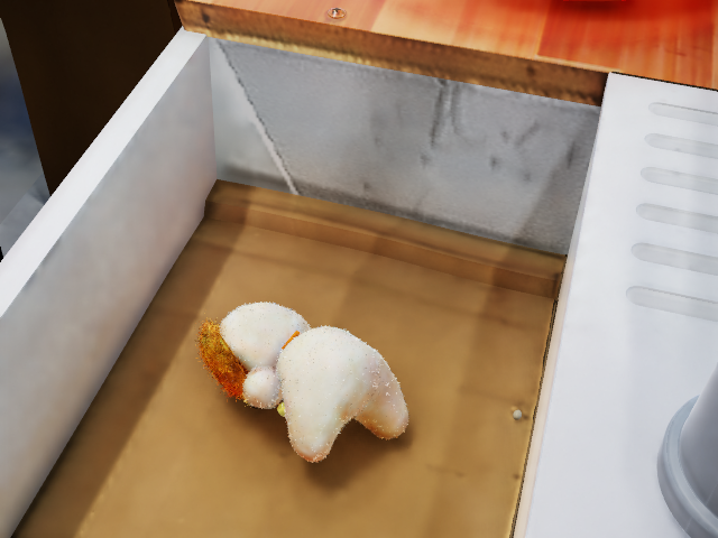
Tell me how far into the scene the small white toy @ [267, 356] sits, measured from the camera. Measured from the camera, the small white toy @ [267, 356] is 34.7 centimetres away.
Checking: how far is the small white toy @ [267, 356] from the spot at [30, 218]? The distance of the small white toy @ [267, 356] from the spot at [30, 218] is about 88.3 centimetres.
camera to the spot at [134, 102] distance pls From where the picture was taken, the spot at [134, 102] is about 36.5 centimetres away.
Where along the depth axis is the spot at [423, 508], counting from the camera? Measured from the camera, the spot at [423, 508] is 34.6 centimetres away.
